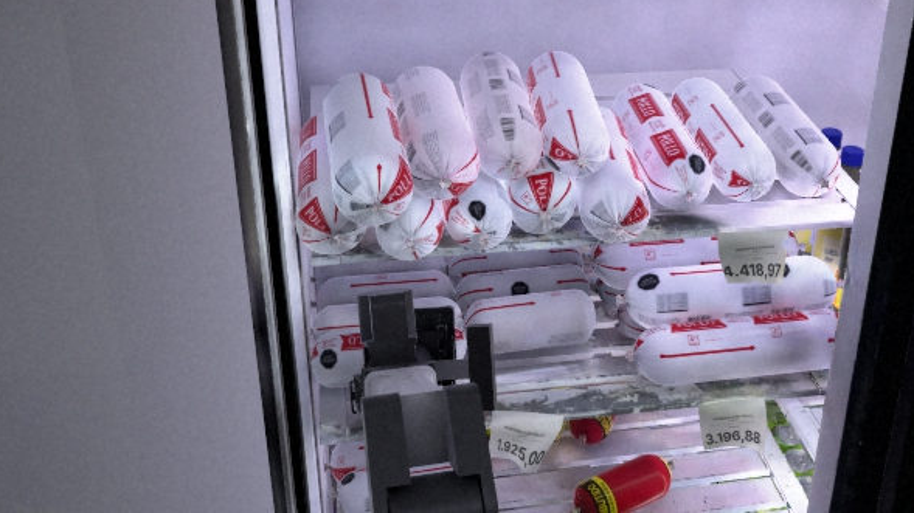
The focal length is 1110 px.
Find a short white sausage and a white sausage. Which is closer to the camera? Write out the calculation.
Short white sausage: at (574, 320), depth: about 140.0 cm
White sausage: at (385, 168), depth: about 106.3 cm
Comparison: 106.3 < 140.0
Answer: white sausage
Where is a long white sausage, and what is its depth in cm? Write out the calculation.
Location: (700, 351)
Edge pixels: (729, 317), (735, 377)
Span in the image = sqrt((735 - 729)^2 + (377 - 317)^2) = 60 px
Real span: about 7.3 cm
Distance from the camera = focal length * real span / span in the image = 1110 * 7.3 / 60 = 135.1 cm
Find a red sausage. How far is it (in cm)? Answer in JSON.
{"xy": [643, 470], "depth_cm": 147.9}
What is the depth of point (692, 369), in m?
1.33
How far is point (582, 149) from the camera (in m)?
1.17
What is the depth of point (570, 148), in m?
1.17
